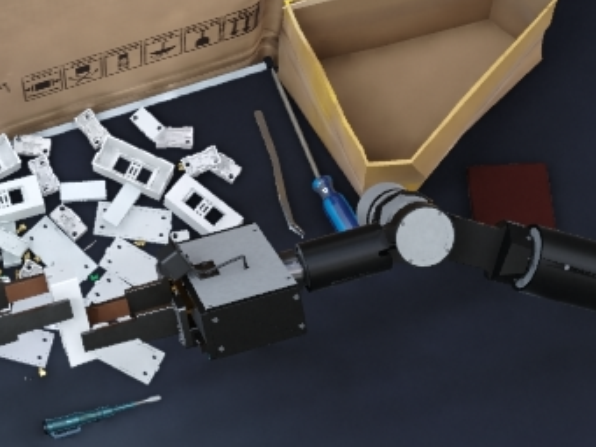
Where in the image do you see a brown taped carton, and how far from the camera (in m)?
(390, 63), 1.799 m

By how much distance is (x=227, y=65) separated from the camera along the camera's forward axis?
70.43 inches

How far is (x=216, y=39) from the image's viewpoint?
1.725 meters

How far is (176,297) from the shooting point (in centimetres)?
137.9

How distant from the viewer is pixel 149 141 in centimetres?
176.6

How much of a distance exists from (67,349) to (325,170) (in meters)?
0.479

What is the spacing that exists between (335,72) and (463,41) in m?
0.145

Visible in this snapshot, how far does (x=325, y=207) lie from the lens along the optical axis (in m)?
1.741

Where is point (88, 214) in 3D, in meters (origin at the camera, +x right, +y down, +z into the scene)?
(-0.217, -0.009, 1.733)

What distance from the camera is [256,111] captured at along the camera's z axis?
5.854 feet

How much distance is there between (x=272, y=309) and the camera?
1.355 m

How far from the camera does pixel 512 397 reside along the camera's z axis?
1.709m

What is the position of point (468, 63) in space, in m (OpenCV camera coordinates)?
(0.182, -0.171, 1.808)
